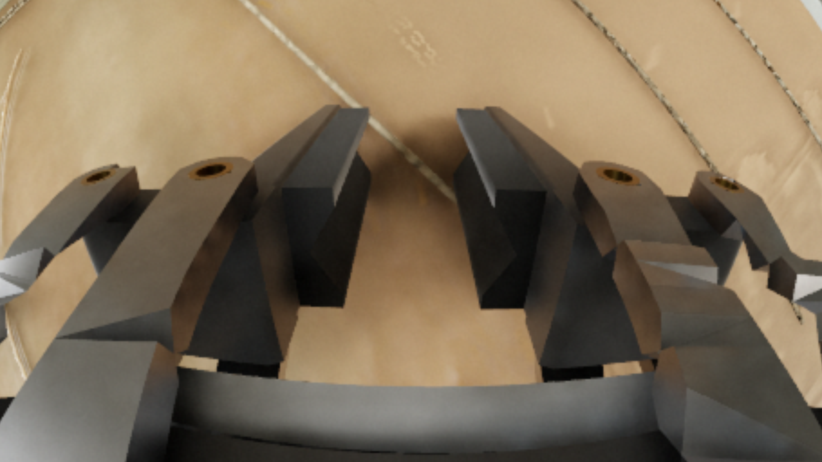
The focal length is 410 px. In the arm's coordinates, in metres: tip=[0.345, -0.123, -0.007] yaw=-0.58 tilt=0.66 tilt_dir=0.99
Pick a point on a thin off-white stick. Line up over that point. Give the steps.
Thin off-white stick: pixel (271, 26)
Going straight down, the gripper lands at: (412, 155)
Offset right in the picture ≈ -0.046 m
Offset up in the picture ≈ 0.047 m
Picture right, in the arm's axes = (cos(yaw), sin(yaw)) = (cos(-0.58), sin(-0.58)) = (0.836, -0.548)
Picture up, in the arm's axes = (-sin(yaw), cos(yaw)) = (0.548, 0.836)
Move = offset right · picture right + offset up · picture up = -0.046 · (0.836, -0.548) + 0.047 · (0.548, 0.836) = (-0.013, 0.065) m
Goal = tip + move = (0.345, -0.123) + (-0.013, 0.065) = (0.332, -0.058) m
Length of the move = √((-0.013)² + 0.065²) = 0.066 m
Lined up before moving (within 0.02 m)? 0.066 ≥ 0.02, so no
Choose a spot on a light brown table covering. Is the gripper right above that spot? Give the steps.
Light brown table covering: pixel (450, 31)
Going straight down, the gripper lands at: (412, 155)
Offset right in the picture ≈ 0.013 m
Offset up in the picture ≈ 0.046 m
Picture right, in the arm's axes = (cos(yaw), sin(yaw)) = (cos(-0.58), sin(-0.58)) = (0.836, -0.548)
Picture up, in the arm's axes = (-sin(yaw), cos(yaw)) = (0.548, 0.836)
Move = offset right · picture right + offset up · picture up = 0.013 · (0.836, -0.548) + 0.046 · (0.548, 0.836) = (0.036, 0.031) m
Goal = tip + move = (0.345, -0.123) + (0.036, 0.031) = (0.381, -0.092) m
Length of the move = √(0.036² + 0.031²) = 0.048 m
Lined up (within 0.02 m)? 0.048 ≥ 0.02, so no
